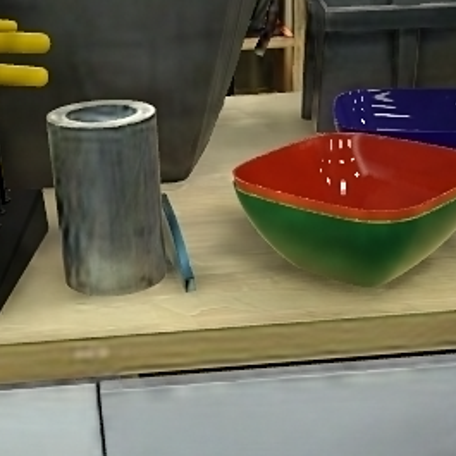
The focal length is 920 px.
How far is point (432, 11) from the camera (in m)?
1.16
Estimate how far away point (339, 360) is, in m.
1.03
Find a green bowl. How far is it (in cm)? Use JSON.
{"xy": [374, 260], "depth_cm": 76.7}
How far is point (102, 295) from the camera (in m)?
0.83
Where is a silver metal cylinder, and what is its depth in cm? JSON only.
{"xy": [104, 258], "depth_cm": 81.0}
